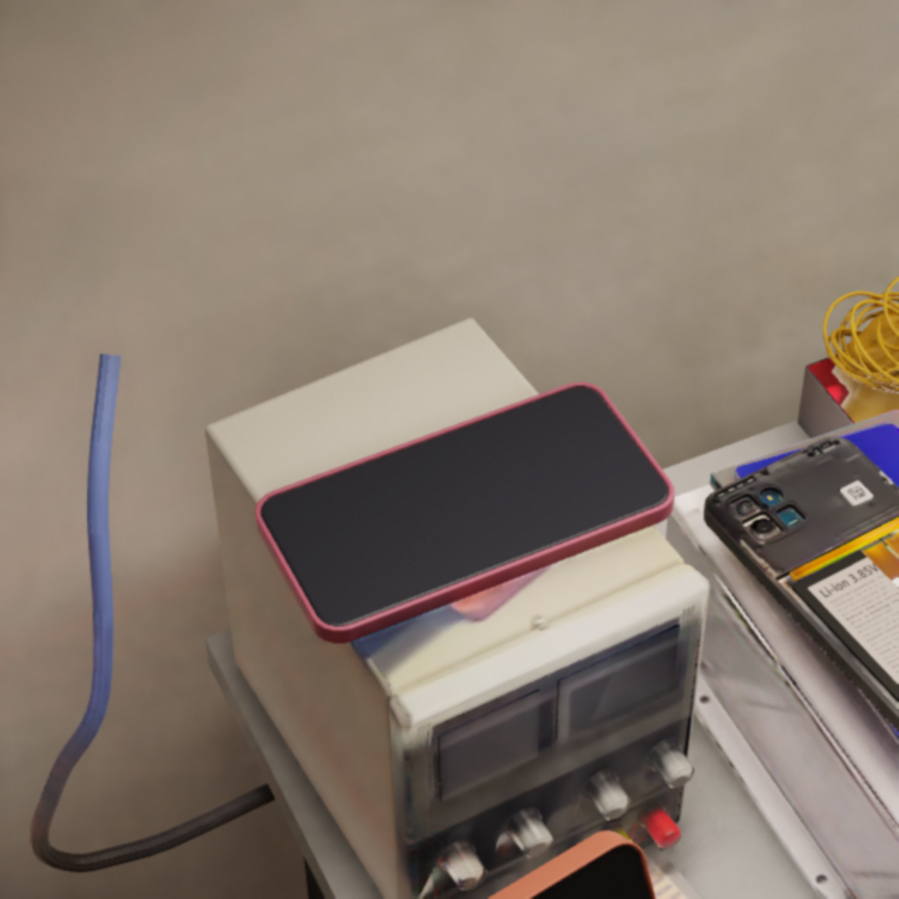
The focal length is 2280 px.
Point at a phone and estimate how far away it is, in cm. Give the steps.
Position in the image: (405, 561)
Opposite edges: (283, 577), (640, 439)
Size in the image = √((640 - 283)² + (577 - 439)²) = 383 px
Physical size ≈ 14.9 cm
Depth = focal length × physical size / size in the image = 2280 × 14.9 / 383 = 88.7 cm
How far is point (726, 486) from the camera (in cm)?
92.3
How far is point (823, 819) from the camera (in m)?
0.922
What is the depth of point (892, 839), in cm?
86.2
